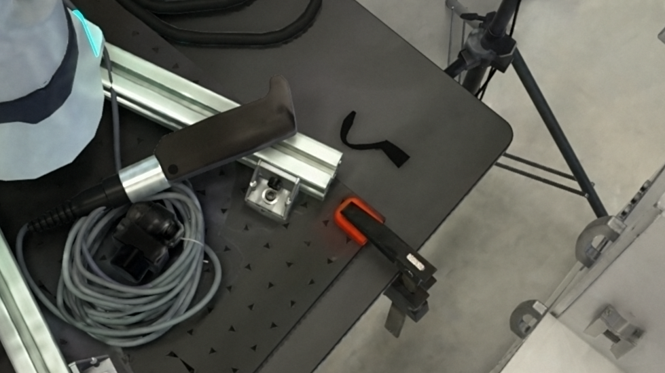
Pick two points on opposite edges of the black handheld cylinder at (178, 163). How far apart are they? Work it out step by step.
True size: about 21.4 cm
Endpoints: (74, 221), (291, 101)
Size in pixels = sqrt((291 - 74)^2 + (221 - 101)^2) = 248 px
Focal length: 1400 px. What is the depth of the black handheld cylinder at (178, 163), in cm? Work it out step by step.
Depth = focal length * true size / size in pixels = 1400 * 21.4 / 248 = 120.8 cm
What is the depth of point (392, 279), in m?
1.250
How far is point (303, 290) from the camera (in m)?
1.226
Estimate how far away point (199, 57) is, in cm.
131.2
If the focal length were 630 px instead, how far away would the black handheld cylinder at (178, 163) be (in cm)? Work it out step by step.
Depth = focal length * true size / size in pixels = 630 * 21.4 / 248 = 54.4 cm
